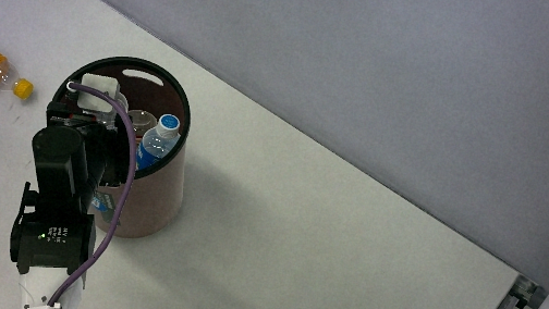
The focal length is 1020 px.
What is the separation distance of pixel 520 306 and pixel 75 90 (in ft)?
2.702

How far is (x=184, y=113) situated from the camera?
1447mm

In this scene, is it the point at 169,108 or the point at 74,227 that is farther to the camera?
the point at 169,108

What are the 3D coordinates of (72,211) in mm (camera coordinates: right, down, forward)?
(-226, 64, 1144)

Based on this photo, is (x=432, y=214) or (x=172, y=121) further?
(x=432, y=214)

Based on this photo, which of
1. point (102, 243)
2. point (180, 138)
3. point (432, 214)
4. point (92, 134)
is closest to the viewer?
point (102, 243)

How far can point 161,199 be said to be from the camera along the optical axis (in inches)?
59.83

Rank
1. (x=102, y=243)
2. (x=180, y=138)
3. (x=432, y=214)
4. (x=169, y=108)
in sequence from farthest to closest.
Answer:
(x=432, y=214) > (x=169, y=108) > (x=180, y=138) > (x=102, y=243)

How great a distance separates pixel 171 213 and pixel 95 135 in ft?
1.292

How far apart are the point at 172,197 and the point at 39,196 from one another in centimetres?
43.8

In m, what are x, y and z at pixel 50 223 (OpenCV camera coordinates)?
(-0.248, 0.077, 1.135)

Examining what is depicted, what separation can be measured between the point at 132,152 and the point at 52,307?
188mm

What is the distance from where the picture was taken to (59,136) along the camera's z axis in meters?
1.137

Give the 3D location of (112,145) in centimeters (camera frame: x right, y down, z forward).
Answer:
(-19.5, -1.1, 123.6)

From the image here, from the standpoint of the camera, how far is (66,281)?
3.530ft

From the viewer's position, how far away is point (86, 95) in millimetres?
1193

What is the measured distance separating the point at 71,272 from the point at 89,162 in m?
0.168

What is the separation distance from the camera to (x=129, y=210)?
59.31 inches

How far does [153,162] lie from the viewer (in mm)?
1467

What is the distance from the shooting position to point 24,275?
3.578ft

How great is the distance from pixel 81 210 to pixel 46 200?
41 millimetres

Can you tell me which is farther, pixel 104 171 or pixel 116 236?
pixel 116 236

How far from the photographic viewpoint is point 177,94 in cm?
148.2
